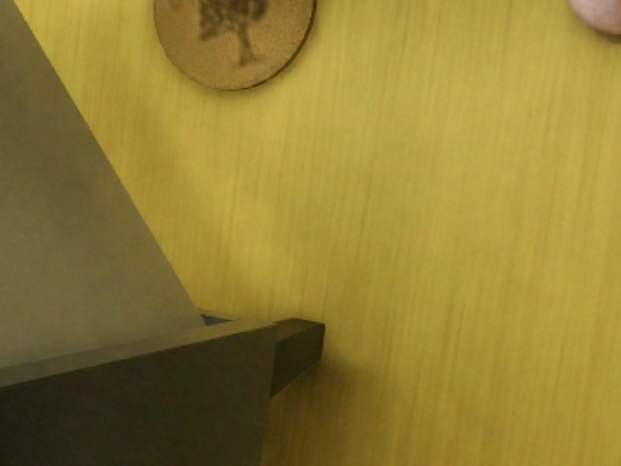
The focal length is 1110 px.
How much further from the camera does point (257, 24) appear to be than point (136, 303)? Tell me briefly. -> Estimated 6.8 in.
Work out how far the round cork coaster at (238, 14) is from the camera's viewpoint. Answer in a sentence. -> The depth is 25.0 in.
Camera-to-point (272, 394) range? Tell me briefly. -> 22.9 in from the camera.
depth of point (47, 423)
Answer in a sentence. -> It's about 13.5 in away.
